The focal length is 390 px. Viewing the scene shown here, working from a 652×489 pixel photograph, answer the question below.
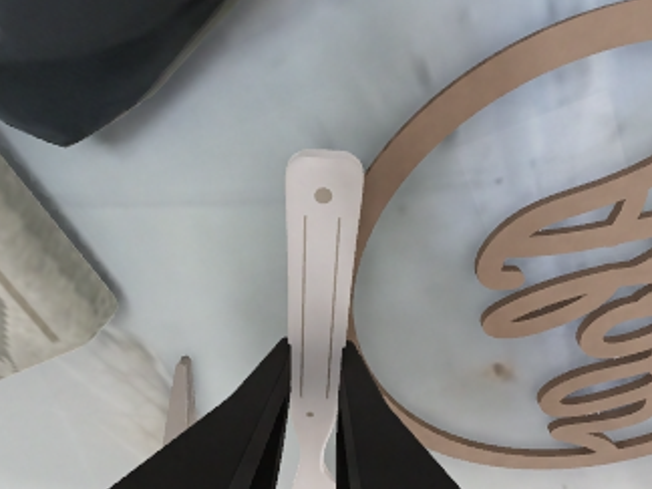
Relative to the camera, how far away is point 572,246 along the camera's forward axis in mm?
115

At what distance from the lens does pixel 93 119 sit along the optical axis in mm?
90

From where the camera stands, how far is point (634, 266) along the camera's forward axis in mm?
119

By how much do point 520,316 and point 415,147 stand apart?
74 mm

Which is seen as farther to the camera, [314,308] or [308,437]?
[308,437]

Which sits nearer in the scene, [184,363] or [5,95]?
[5,95]

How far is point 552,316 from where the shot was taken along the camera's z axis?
13.1 cm

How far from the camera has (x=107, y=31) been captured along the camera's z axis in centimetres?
7.2

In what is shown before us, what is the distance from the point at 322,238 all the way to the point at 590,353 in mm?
116

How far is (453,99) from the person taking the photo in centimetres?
9.2

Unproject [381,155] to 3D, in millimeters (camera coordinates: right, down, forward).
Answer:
(15, -24, 102)

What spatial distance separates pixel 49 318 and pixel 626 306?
17.6 centimetres

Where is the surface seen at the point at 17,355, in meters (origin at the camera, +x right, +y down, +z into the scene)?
(-0.088, 0.030, 0.123)

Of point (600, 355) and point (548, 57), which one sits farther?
point (600, 355)

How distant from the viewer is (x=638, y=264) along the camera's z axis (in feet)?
0.387

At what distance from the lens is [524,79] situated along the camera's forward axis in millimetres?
89

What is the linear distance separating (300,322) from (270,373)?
0.015 meters
